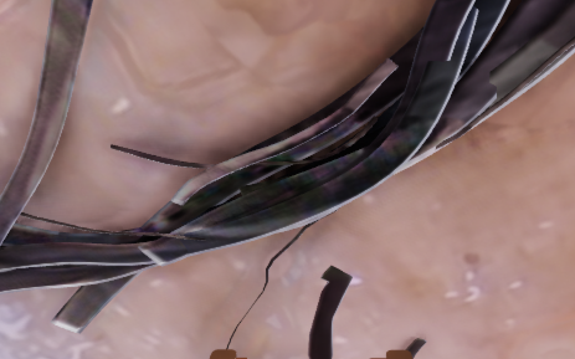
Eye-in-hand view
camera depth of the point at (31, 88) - 202 millimeters
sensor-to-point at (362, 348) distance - 283 millimeters
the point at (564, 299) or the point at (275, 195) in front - the point at (275, 195)
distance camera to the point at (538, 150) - 210 millimeters
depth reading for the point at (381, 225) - 234 millimeters
